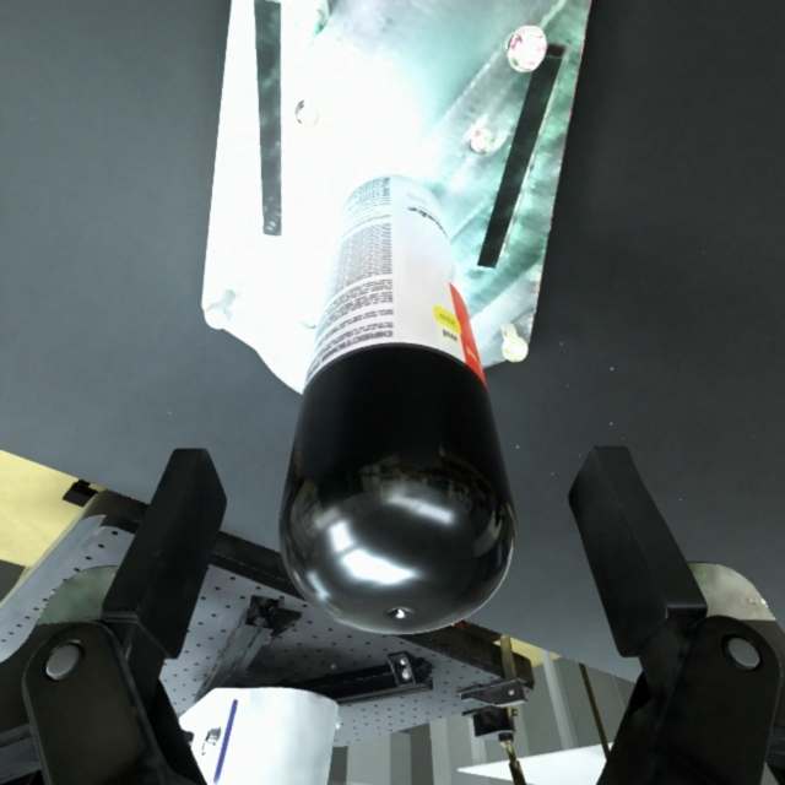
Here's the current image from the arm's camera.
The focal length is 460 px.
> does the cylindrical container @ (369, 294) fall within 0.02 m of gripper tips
nope
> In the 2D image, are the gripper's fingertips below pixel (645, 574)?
nope
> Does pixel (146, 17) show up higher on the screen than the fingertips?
yep
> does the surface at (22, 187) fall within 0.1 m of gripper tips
nope
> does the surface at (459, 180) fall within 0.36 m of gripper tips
yep
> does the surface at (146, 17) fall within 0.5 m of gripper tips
yep
